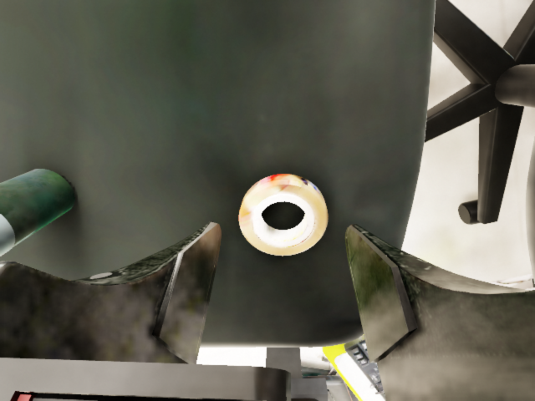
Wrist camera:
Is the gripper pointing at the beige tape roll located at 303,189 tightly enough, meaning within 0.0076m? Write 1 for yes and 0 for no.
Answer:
0
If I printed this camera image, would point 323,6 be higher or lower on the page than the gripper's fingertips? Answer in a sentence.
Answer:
In the camera image, point 323,6 appears higher than the gripper's fingertips.
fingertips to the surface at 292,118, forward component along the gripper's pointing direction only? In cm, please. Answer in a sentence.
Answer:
For the fingertips to be even with the surface at 292,118, the arm must advance 3.8cm.
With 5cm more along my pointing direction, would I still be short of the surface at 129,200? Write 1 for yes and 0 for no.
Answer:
0
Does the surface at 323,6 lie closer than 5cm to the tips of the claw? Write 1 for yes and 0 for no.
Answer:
0
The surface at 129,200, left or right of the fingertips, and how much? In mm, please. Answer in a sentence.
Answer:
In the left-right direction, the surface at 129,200 is displaced from the claw by 95mm to the left.
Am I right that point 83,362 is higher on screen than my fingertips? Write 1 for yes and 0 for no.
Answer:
0.
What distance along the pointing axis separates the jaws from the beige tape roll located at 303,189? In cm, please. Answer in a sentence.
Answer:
Ignoring sideways offset, the beige tape roll located at 303,189 is ahead of the fingertips along the gripper's axis by 1.2cm.
